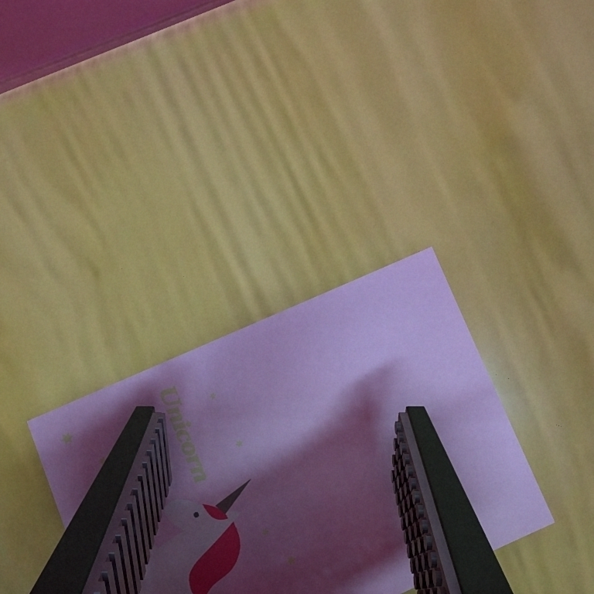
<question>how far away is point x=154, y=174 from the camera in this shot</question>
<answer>That's 189 millimeters.</answer>
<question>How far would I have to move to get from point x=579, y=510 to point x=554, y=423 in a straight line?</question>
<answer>Roughly 28 millimeters in a straight line.</answer>
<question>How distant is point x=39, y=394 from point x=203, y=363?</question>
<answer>About 53 millimeters.</answer>
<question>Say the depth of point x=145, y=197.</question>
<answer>About 189 millimeters from the camera.</answer>
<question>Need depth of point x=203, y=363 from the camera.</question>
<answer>It's roughly 184 millimeters from the lens.</answer>
